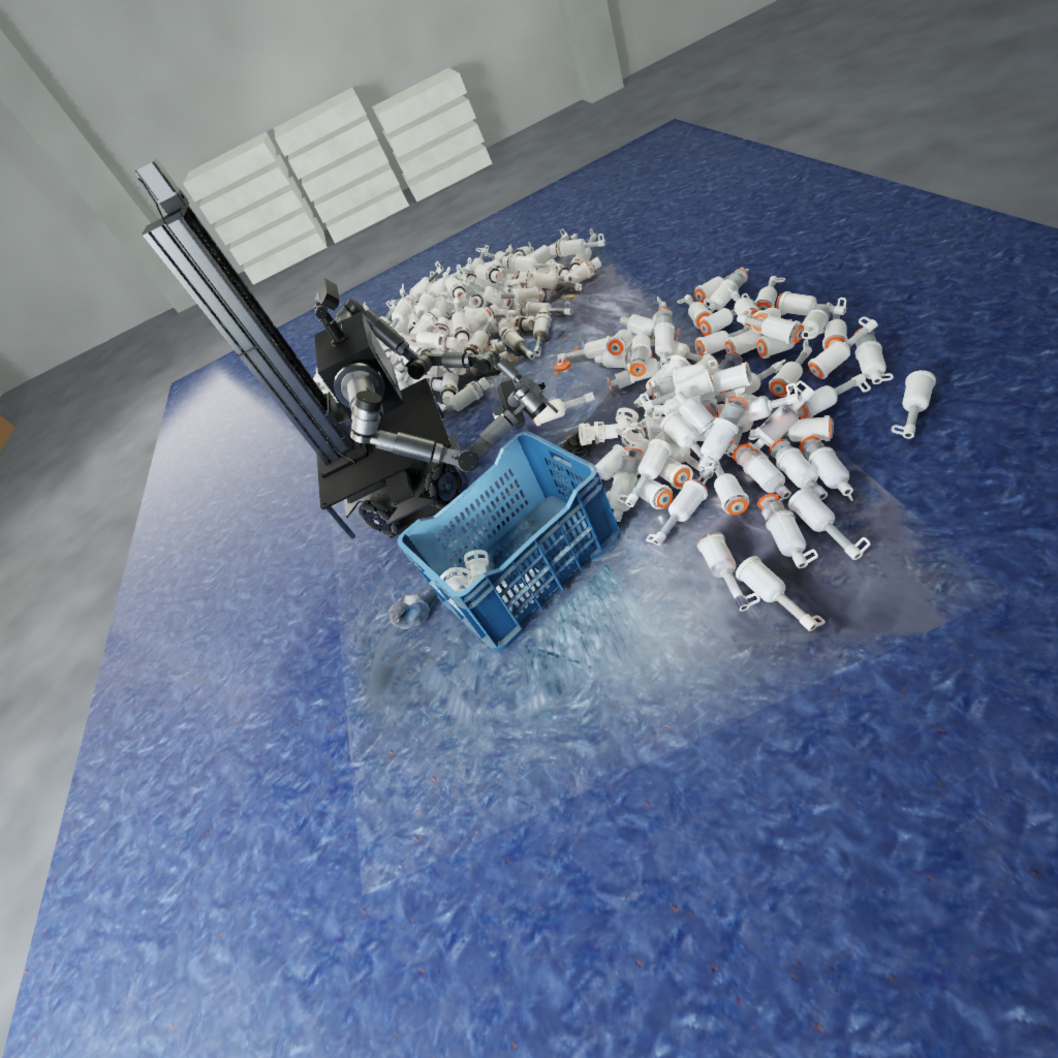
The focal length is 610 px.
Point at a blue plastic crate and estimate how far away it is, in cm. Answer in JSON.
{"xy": [543, 531], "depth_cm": 177.5}
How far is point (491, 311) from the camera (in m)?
3.045
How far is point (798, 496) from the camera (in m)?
1.789
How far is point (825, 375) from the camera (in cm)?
213.1
